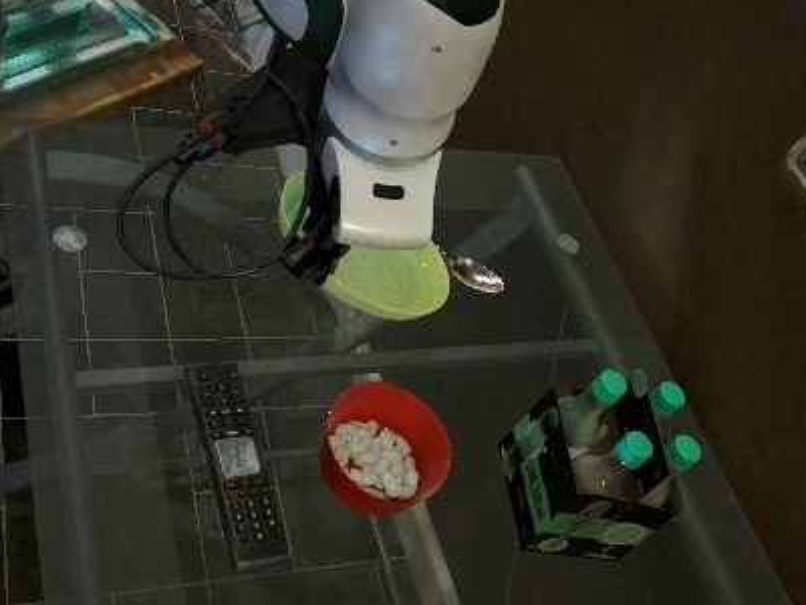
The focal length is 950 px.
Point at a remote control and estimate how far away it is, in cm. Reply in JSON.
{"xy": [220, 432], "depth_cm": 80.0}
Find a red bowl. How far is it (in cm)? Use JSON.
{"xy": [361, 408], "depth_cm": 88.2}
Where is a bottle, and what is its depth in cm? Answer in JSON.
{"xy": [609, 478], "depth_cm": 80.3}
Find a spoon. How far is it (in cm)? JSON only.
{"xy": [486, 277], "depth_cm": 107.1}
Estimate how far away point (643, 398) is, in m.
0.831
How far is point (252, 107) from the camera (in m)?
0.660
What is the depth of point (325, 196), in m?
0.662
